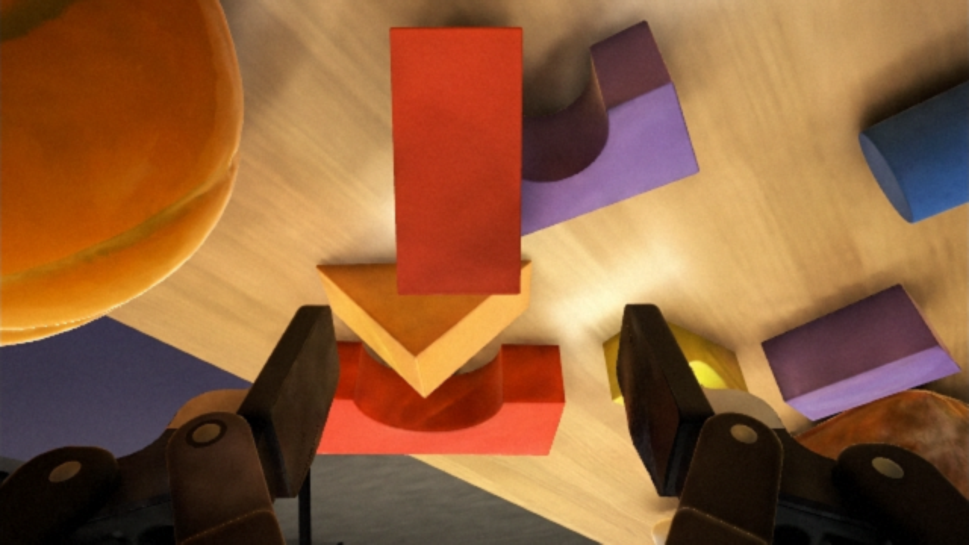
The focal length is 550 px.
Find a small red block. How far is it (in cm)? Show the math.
Pixel: (470, 162)
Edge pixels: (455, 27), (455, 295)
Span in pixels = 295 - 27 = 268 px
Physical span ≈ 7.4 cm
Distance from the camera = focal length * physical span / span in pixels = 550 * 7.4 / 268 = 15.2 cm
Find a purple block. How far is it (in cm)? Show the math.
Pixel: (863, 368)
Edge pixels: (841, 308), (878, 399)
Span in pixels = sqrt((878 - 841)^2 + (399 - 308)^2) = 98 px
Physical span ≈ 5.3 cm
Distance from the camera = focal length * physical span / span in pixels = 550 * 5.3 / 98 = 29.7 cm
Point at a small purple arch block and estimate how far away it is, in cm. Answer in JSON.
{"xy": [600, 152], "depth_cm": 17.3}
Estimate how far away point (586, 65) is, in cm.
19.1
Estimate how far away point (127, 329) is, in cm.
50.5
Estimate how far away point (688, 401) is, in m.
0.095
